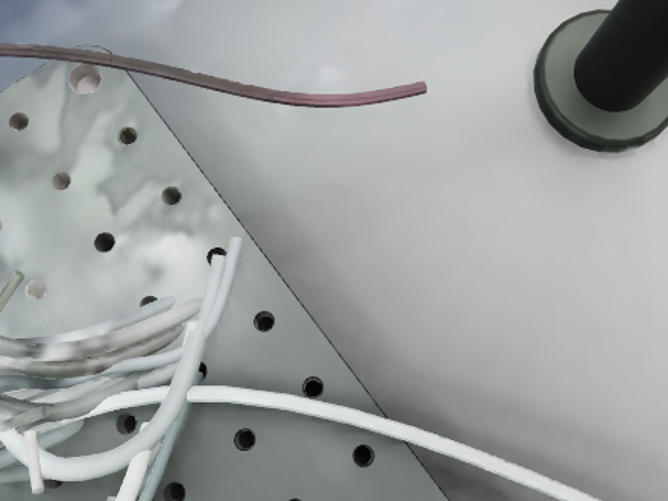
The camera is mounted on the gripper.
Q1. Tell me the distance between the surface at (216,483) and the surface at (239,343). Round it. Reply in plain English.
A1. The straight-line distance between the surface at (216,483) and the surface at (239,343) is 4 cm.

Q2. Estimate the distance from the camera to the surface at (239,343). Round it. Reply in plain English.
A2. The distance from the camera to the surface at (239,343) is 27 cm.

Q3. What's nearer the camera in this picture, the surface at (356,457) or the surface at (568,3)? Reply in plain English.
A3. Out of the surface at (356,457) and the surface at (568,3), closest to the camera is the surface at (356,457).

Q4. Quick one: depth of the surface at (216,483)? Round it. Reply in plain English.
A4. From where the picture was taken, the surface at (216,483) is about 26 cm away.

